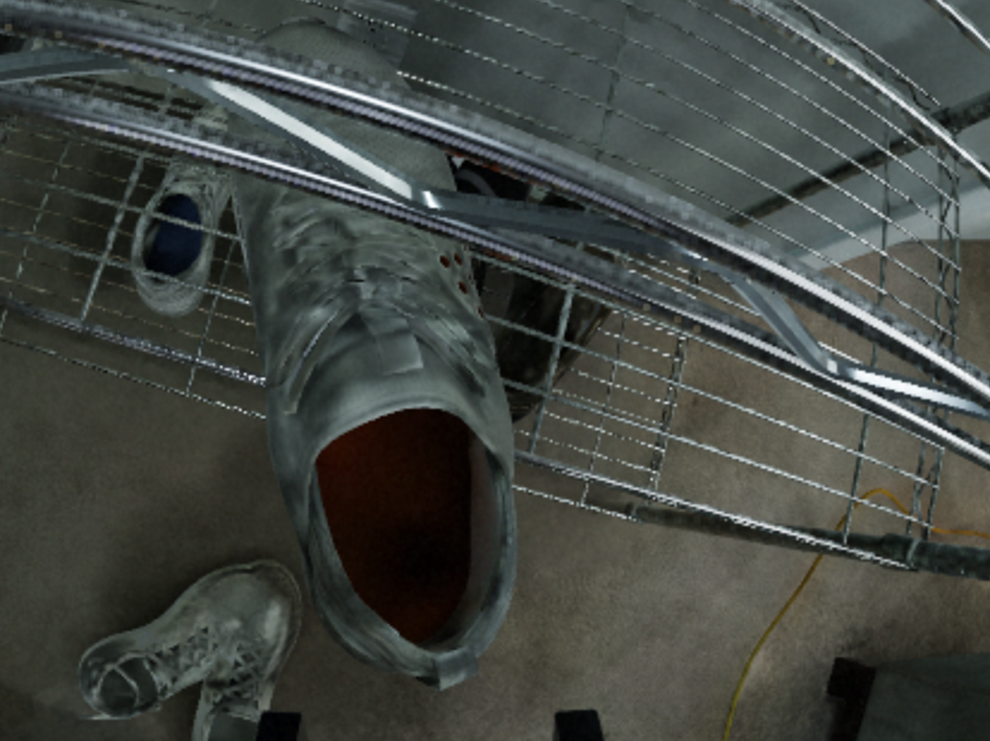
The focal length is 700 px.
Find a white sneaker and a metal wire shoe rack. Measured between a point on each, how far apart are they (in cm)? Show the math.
White sneaker: at (390, 333), depth ≈ 22.1 cm
Metal wire shoe rack: at (627, 213), depth ≈ 6.1 cm
Offset in the image plane ≈ 2.9 cm
Depth offset = 22.1 - 6.1 = 16.0 cm
Straight-line distance = sqrt(offset in the image plane^2 + depth offset^2) = sqrt(2.9^2 + 16.0^2) = 16.3 cm
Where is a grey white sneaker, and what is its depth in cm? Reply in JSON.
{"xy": [237, 701], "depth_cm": 77.2}
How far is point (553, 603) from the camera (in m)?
0.968
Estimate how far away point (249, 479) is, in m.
0.891
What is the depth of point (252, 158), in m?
0.073
